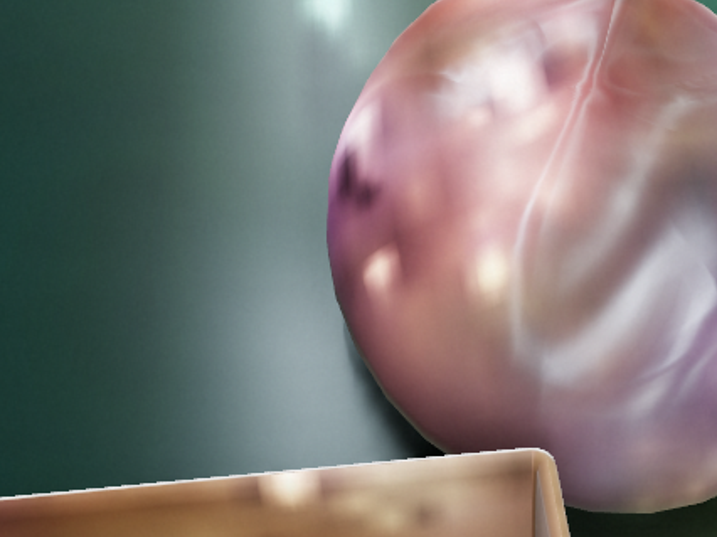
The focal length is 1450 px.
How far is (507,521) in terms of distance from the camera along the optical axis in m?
0.18

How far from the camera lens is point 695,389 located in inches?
7.67

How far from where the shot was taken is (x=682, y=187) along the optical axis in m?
0.21

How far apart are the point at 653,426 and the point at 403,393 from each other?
0.127 feet

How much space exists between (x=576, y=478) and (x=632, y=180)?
4.4cm

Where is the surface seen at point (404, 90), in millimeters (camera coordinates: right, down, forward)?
(7, -28, 232)

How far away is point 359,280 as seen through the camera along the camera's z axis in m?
0.22

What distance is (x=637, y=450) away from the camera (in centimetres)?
19.7

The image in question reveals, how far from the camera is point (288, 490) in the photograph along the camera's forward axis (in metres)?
0.17

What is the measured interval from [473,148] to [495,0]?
0.04 m

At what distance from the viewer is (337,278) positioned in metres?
0.23

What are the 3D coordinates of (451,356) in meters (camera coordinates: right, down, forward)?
(0.013, 0.012, 0.205)

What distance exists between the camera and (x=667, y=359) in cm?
19.5

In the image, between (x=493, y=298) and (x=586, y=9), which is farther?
(x=586, y=9)

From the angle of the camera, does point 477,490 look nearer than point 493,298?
Yes

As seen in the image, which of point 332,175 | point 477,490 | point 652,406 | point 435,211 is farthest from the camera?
point 332,175

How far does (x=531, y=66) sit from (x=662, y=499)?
0.235ft

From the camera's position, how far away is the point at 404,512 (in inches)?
6.96

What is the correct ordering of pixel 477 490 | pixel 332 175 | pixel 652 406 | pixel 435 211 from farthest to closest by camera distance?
1. pixel 332 175
2. pixel 435 211
3. pixel 652 406
4. pixel 477 490

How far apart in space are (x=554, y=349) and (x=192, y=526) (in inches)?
2.21

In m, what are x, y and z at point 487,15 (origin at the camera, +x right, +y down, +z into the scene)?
(0.021, -0.042, 0.241)

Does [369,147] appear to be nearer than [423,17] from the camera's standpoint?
Yes

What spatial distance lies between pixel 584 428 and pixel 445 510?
0.03 m
